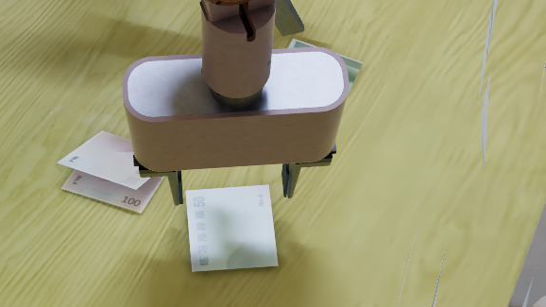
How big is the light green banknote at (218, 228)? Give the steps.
Real size ≈ 6.8 cm
Opposite edges: (189, 231), (273, 225)
Size in pixels = √((273 - 189)² + (231 - 225)²) = 84 px
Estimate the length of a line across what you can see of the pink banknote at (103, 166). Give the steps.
Real size ≈ 8.1 cm
Opposite edges: (67, 155), (160, 184)
Size in pixels = √((160 - 67)² + (184 - 155)²) = 97 px
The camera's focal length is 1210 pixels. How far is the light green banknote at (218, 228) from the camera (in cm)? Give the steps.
Distance from the camera = focal length × real size / size in pixels = 1210 × 6.8 / 84 = 98.0 cm
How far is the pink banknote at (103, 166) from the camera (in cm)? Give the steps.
Distance from the camera = focal length × real size / size in pixels = 1210 × 8.1 / 97 = 101.0 cm
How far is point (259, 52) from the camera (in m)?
0.720
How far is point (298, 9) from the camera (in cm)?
117.1
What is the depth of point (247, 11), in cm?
69.8
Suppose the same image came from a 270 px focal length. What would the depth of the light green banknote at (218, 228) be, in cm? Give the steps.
Distance from the camera = focal length × real size / size in pixels = 270 × 6.8 / 84 = 21.9 cm
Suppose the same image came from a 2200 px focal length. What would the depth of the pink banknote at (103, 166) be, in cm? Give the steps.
Distance from the camera = focal length × real size / size in pixels = 2200 × 8.1 / 97 = 183.7 cm
